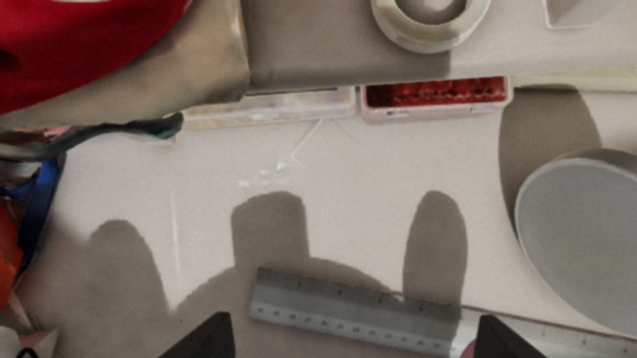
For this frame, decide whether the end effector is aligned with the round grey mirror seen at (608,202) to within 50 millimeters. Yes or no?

No.

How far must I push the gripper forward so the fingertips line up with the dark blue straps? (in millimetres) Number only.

157

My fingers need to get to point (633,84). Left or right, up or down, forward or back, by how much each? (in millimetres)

right: 164 / up: 12 / forward: 192

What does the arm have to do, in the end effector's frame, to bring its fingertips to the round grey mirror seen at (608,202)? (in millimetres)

right: 117 / down: 22 / forward: 107

